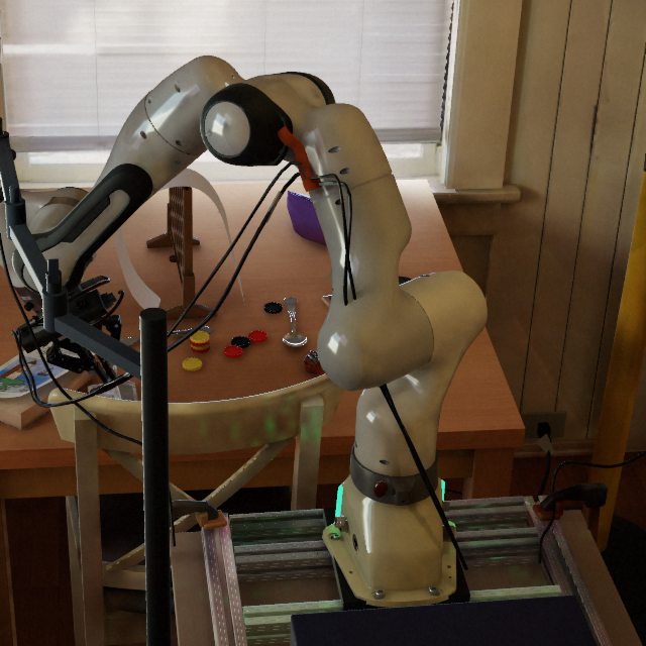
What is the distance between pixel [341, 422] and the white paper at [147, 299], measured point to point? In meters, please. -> 0.47 m.
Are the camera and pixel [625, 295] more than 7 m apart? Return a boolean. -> False
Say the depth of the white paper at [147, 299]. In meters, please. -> 2.80 m.
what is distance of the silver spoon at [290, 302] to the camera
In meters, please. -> 2.84 m.
